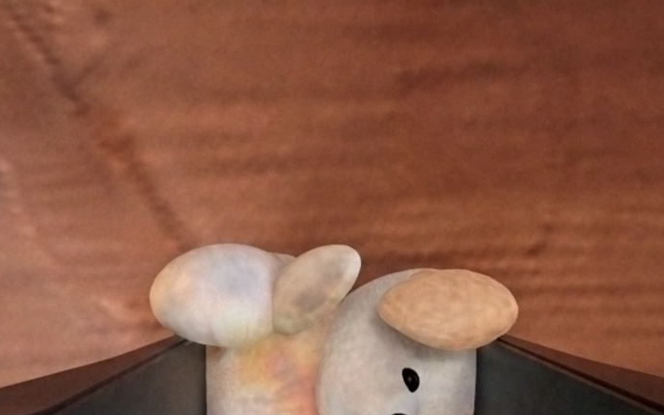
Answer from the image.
Could you estimate how far the plush toy animal at (310, 378) is from the camera? I need it in cm. Answer in JSON.

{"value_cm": 9.9}

Camera-wise, pixel (533, 159) or pixel (214, 351), which is closer? Answer in JSON.

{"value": "pixel (214, 351)"}

How far does pixel (151, 72) lie from the point of view of this shot? I need it in cm. Answer in JSON.

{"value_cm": 13.2}

What is the distance between the camera and pixel (457, 286)? I need it in cm. Answer in JSON.

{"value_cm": 9.4}

Distance from camera: which is greater, pixel (366, 250) or pixel (515, 383)? Answer in JSON.

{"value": "pixel (366, 250)"}

Estimate how far the plush toy animal at (310, 378) lies from pixel (457, 286) in the physical scene. I need it in cm. Answer in JSON.

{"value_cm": 3.0}

distance camera pixel (190, 381)
I need it in cm. Answer in JSON.

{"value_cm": 8.9}

